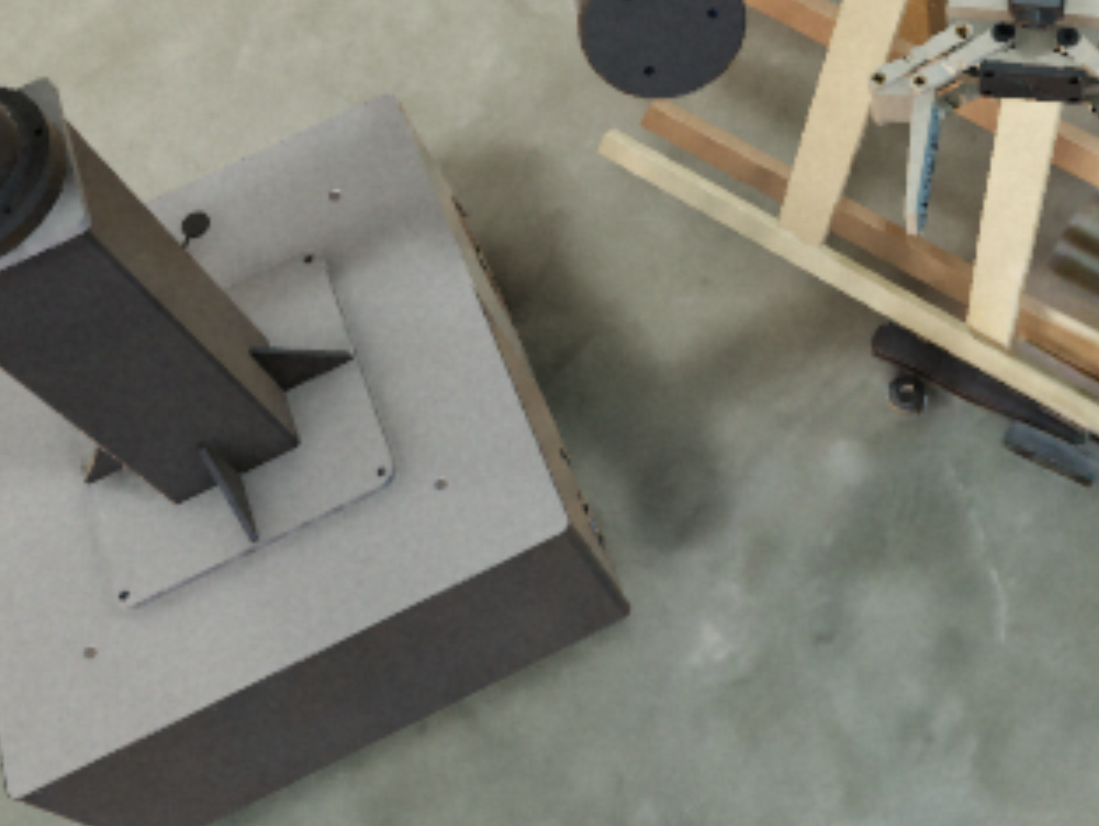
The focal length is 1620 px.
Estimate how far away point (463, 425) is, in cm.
139.9
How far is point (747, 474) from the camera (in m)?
1.641
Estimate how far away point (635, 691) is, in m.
1.548
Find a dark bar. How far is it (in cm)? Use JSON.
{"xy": [925, 355], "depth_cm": 165.0}
